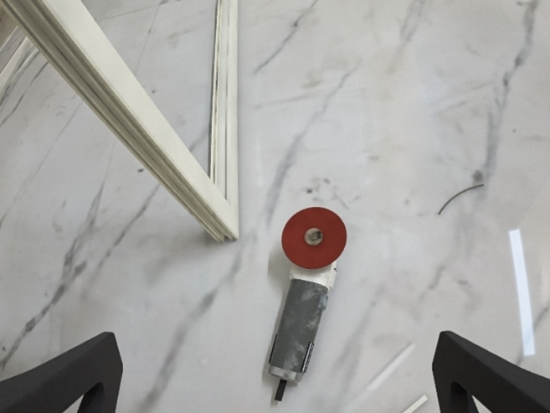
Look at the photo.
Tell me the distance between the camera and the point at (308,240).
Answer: 645 mm.
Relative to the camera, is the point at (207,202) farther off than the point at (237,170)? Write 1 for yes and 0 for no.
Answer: 0
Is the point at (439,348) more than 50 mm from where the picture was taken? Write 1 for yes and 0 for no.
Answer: 1
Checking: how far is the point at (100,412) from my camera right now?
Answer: Roughly 97 mm.
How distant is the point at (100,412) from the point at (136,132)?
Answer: ~414 mm
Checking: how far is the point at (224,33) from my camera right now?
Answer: The depth is 975 mm.
